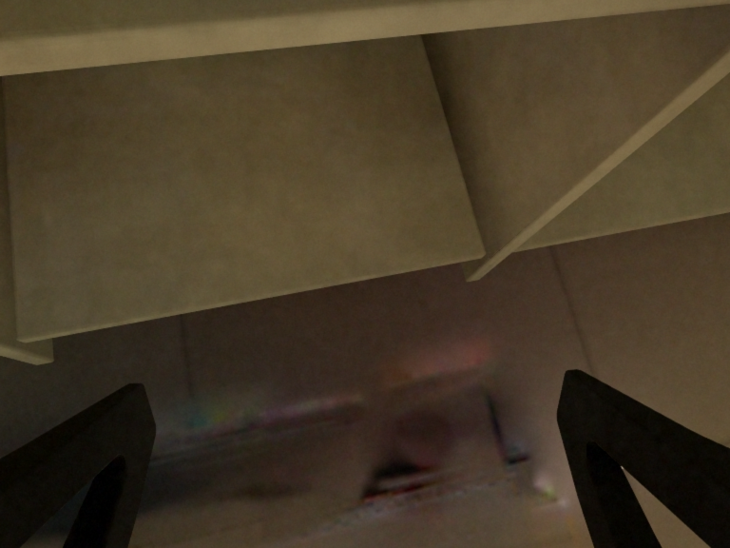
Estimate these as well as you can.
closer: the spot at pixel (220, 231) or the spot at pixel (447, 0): spot at pixel (447, 0)
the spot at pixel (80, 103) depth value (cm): 61.0
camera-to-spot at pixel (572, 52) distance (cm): 40.3
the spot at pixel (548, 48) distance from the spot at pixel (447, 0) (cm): 26.1
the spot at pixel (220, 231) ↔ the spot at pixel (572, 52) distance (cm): 38.8
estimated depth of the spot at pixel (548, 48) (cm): 43.2
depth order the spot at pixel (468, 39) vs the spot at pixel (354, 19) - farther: spot at pixel (468, 39)
